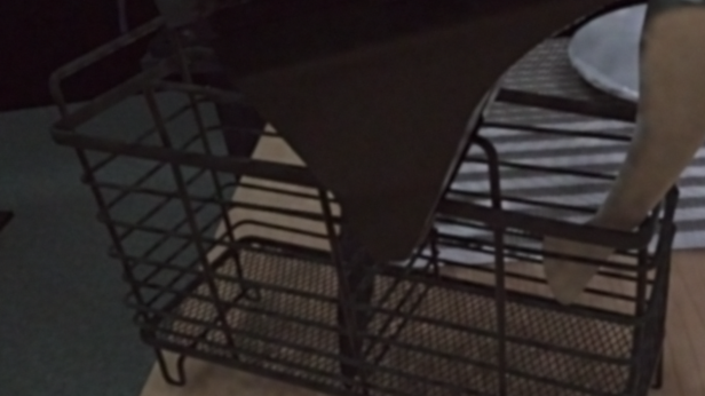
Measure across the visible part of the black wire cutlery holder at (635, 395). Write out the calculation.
True span: about 21.1 cm
Edges: (81, 176), (664, 341)
Span in pixels = sqrt((664 - 81)^2 + (341 - 176)^2) = 606 px
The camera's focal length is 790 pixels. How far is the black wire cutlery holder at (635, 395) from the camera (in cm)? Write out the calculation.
Distance = focal length * true span / span in pixels = 790 * 21.1 / 606 = 27.5 cm
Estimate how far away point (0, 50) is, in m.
1.57
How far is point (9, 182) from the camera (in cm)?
179.3
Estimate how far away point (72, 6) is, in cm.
155.5
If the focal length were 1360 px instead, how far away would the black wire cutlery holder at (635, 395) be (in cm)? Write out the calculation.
Distance = focal length * true span / span in pixels = 1360 * 21.1 / 606 = 47.4 cm
